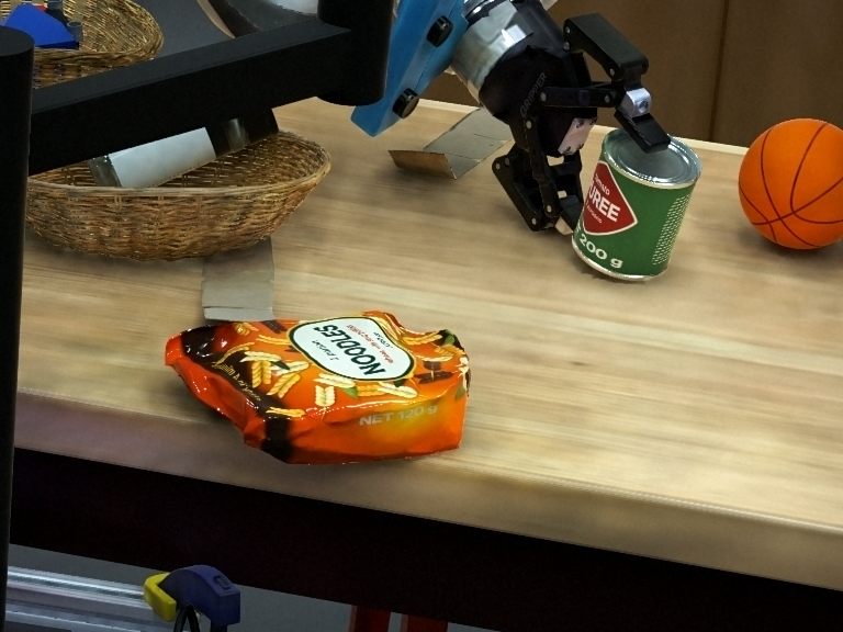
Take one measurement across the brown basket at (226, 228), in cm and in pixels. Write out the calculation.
True span ≈ 18.4 cm
Opposite edges: (30, 228), (319, 180)
Apparent span = √((319 − 30)² + (228 − 180)²) = 293 px
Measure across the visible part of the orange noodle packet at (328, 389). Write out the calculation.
True span ≈ 15.2 cm
Opposite edges: (202, 400), (470, 377)
Apparent span = √((470 − 202)² + (400 − 377)²) = 269 px
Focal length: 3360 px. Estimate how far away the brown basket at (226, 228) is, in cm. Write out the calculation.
Depth = focal length × true span / apparent span = 3360 × 18.4 / 293 = 211.0 cm
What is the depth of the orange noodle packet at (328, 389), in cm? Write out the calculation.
Depth = focal length × true span / apparent span = 3360 × 15.2 / 269 = 189.9 cm
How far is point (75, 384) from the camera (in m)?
1.96
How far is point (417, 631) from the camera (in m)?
2.67
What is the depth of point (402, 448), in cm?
188.9
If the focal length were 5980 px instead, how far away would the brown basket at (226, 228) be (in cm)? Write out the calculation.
Depth = focal length × true span / apparent span = 5980 × 18.4 / 293 = 375.5 cm
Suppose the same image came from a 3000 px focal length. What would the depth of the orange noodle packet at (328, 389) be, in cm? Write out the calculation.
Depth = focal length × true span / apparent span = 3000 × 15.2 / 269 = 169.5 cm
